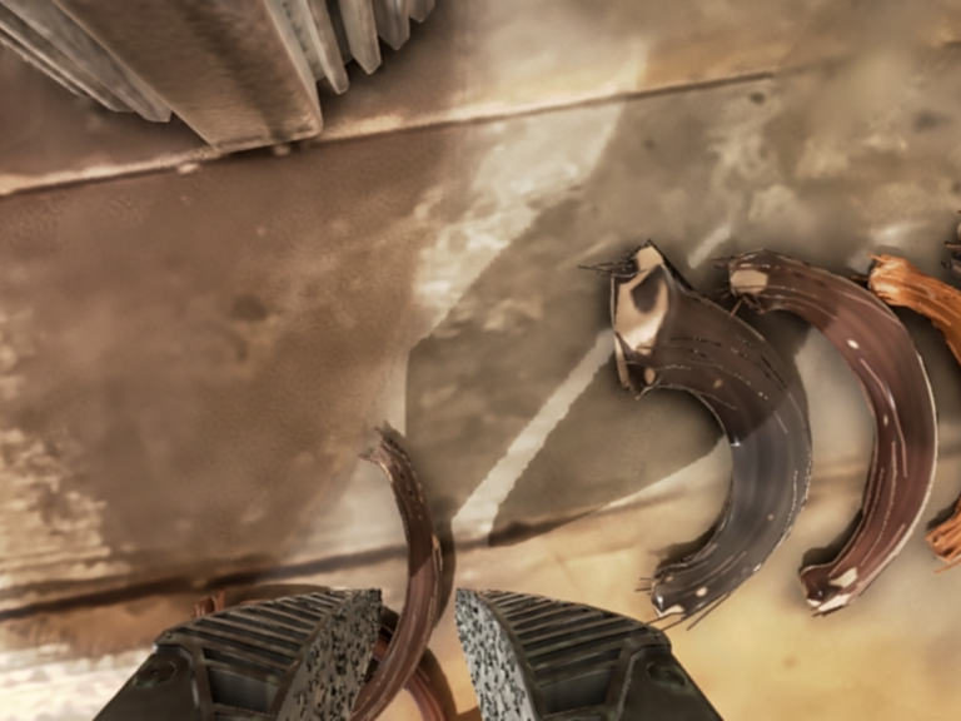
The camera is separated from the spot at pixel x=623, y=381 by 124 millimetres.
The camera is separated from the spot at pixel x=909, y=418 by 121 millimetres.
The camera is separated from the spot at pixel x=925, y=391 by 121 millimetres.
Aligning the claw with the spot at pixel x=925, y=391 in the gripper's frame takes 132 millimetres to the right and 49 millimetres up.
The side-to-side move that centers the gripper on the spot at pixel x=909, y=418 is 128 millimetres to the right.
